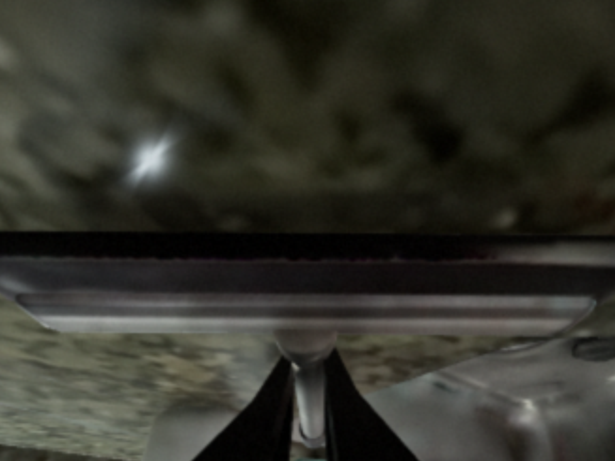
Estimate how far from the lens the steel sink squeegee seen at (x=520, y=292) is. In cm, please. I'd estimate 8.5 cm.
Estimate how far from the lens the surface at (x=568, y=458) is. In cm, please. I'd estimate 56.0 cm.
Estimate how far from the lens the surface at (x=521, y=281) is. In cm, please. I'd estimate 8.1 cm.
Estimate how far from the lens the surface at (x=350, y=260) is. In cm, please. I'd estimate 7.7 cm.
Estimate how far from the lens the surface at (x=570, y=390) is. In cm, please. I'd estimate 55.6 cm.
